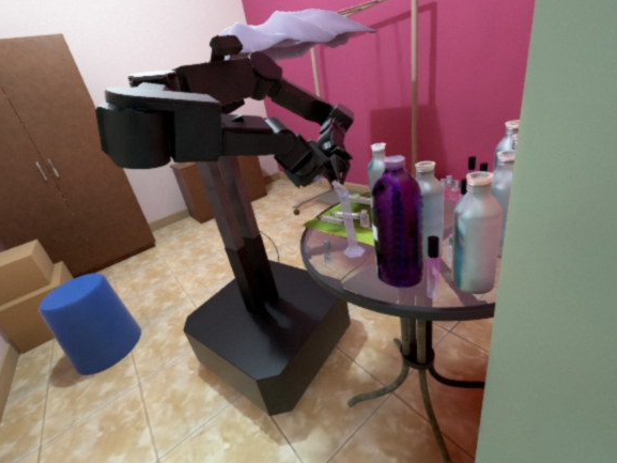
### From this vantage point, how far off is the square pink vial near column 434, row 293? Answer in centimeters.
55.2 centimetres

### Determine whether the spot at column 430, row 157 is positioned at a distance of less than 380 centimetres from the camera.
yep

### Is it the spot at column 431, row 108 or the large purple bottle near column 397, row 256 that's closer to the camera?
the large purple bottle near column 397, row 256

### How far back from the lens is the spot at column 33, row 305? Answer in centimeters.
157.5 centimetres

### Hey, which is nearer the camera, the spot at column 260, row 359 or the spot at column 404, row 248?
the spot at column 404, row 248

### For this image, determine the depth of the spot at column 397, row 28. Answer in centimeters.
202.0 centimetres

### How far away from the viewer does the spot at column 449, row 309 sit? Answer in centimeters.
53.4 centimetres

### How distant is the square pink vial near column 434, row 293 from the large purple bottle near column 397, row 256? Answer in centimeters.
9.1 centimetres

